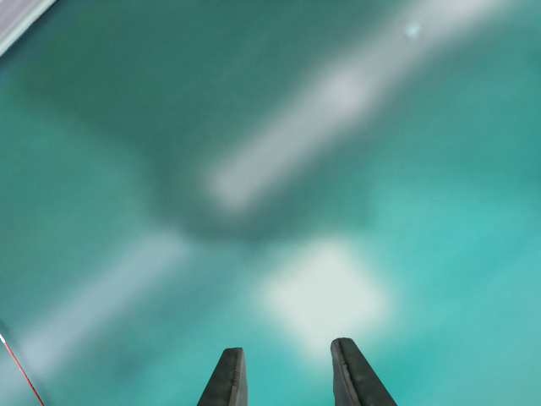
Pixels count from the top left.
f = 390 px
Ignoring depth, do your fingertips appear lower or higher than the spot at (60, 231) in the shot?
lower

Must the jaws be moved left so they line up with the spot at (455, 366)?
no

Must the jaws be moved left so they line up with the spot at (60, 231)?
yes

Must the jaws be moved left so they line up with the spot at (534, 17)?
no

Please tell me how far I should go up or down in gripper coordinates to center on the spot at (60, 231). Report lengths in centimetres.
2.5 down

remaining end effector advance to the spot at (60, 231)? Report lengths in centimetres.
9.6

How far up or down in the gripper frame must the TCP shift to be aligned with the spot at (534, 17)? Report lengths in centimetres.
7.0 up

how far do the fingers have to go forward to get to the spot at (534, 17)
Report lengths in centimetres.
11.6

